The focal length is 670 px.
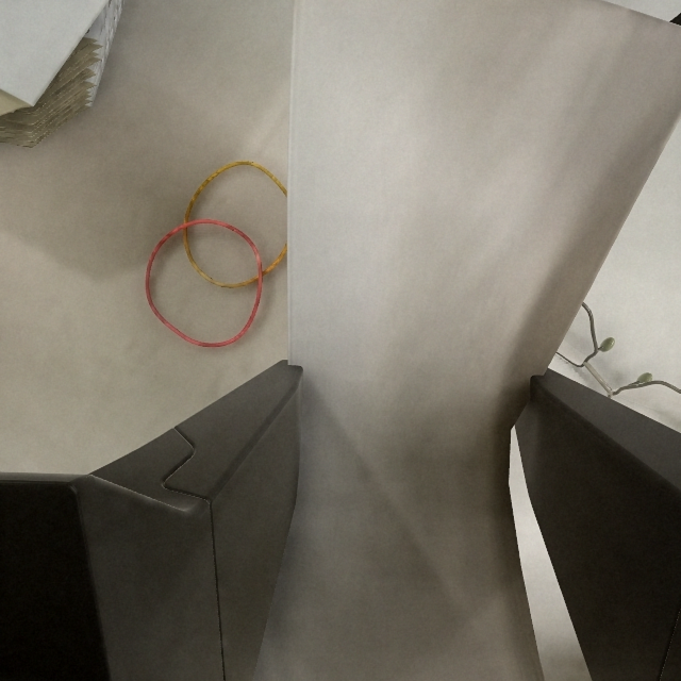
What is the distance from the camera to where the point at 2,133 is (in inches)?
11.94

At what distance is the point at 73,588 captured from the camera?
0.134 feet

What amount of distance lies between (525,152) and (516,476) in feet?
0.603

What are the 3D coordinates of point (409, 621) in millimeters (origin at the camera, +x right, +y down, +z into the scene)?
(10, 41, 98)

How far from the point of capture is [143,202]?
298mm

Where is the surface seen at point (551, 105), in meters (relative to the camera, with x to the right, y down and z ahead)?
(0.036, -0.040, 0.113)

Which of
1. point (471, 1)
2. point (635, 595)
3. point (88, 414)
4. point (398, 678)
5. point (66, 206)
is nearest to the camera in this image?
point (635, 595)

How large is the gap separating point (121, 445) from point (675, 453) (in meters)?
0.238

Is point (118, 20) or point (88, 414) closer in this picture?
point (88, 414)

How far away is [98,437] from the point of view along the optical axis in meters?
0.275

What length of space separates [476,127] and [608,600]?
0.246 feet

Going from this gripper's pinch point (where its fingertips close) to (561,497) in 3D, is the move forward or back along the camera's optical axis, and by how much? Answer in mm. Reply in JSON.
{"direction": "back", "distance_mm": 23}

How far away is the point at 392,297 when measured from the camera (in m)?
0.107

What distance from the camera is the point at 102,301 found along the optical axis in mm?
288

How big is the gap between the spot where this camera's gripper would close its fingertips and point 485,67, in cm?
5.8

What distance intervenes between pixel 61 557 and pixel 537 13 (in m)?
0.116

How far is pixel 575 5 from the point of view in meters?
0.118

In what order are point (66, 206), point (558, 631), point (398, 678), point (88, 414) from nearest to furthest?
point (398, 678), point (558, 631), point (88, 414), point (66, 206)

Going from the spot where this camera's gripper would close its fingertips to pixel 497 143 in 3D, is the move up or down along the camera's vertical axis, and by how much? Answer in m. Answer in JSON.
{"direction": "up", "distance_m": 0.042}

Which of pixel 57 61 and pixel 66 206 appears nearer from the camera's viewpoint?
pixel 57 61

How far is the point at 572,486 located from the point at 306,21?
0.090 meters

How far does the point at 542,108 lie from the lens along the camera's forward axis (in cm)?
11.3

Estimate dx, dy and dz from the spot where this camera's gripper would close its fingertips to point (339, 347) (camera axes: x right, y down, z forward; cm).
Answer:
(-1.0, -0.8, -0.8)

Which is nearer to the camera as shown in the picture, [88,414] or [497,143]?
[497,143]

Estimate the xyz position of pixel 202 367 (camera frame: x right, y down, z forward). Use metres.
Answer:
(-0.057, 0.011, 0.281)

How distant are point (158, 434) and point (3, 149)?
0.150 metres

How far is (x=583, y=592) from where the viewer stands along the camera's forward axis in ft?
0.279
